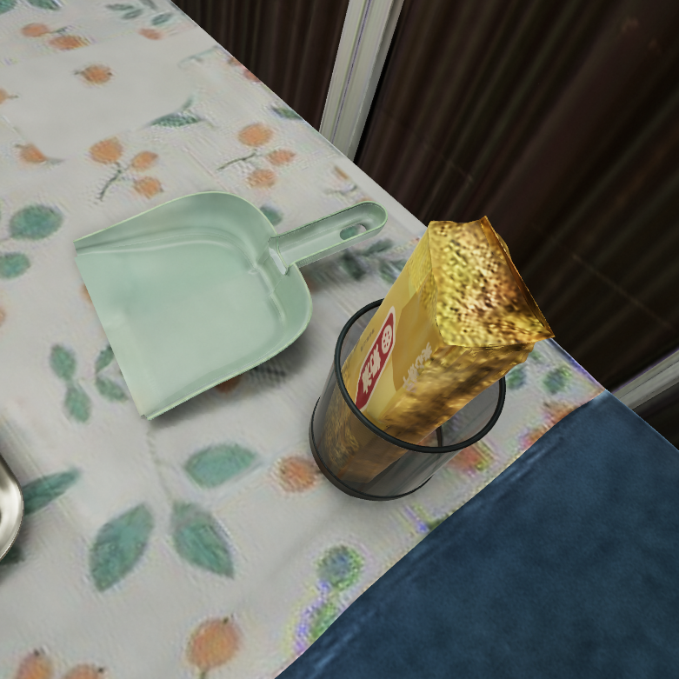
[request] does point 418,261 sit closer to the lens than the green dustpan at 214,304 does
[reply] yes
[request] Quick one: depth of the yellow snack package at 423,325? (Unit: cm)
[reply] 19.7
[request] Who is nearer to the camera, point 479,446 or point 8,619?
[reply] point 8,619
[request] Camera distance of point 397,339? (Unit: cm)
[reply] 21.9
